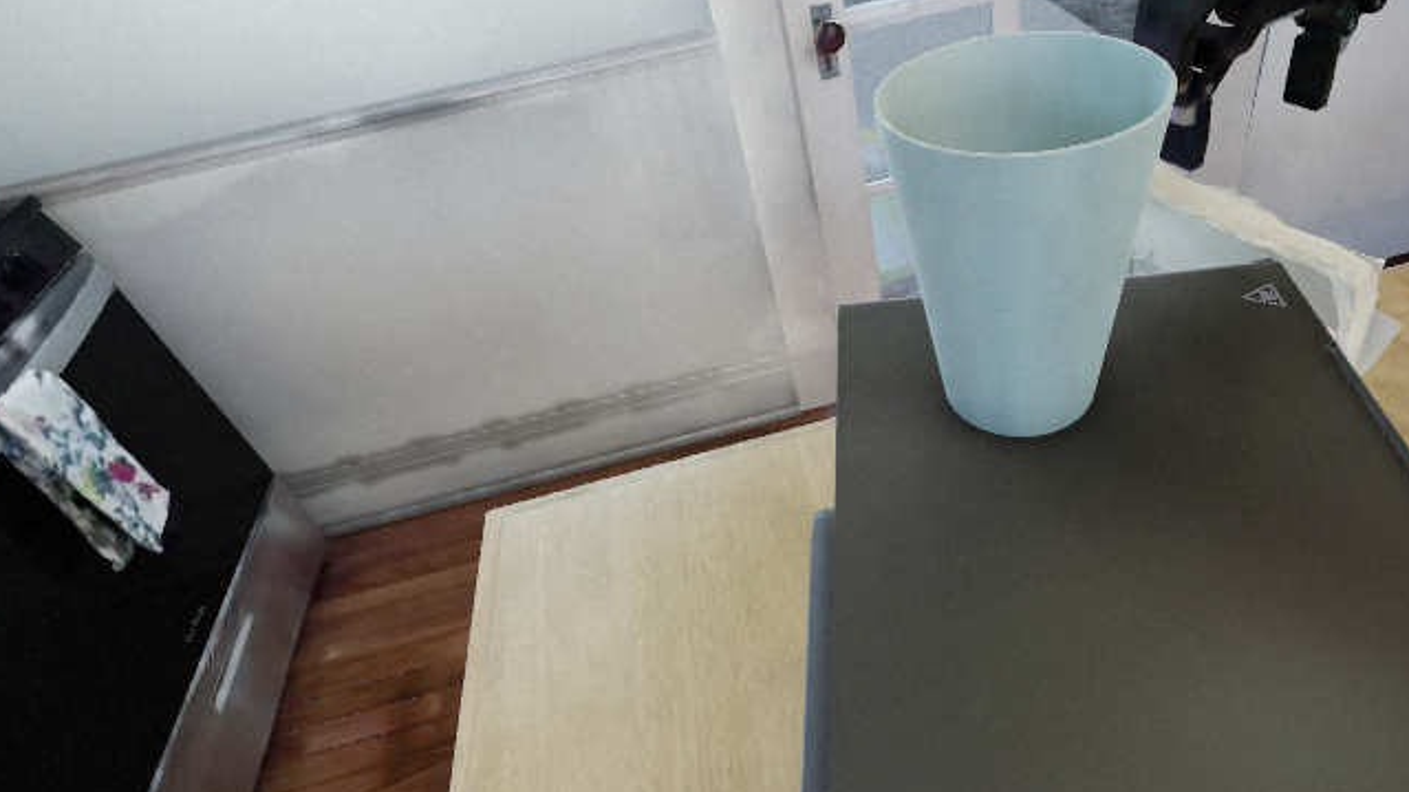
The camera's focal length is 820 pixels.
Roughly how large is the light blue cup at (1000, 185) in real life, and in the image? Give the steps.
Actual size ≈ 13.4 cm
Endpoints: (945, 388), (1042, 31)
Size in pixels = √((1042 − 945)² + (388 − 31)²) = 370 px
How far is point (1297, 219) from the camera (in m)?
1.95
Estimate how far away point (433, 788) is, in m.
1.38
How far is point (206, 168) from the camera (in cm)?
135.3
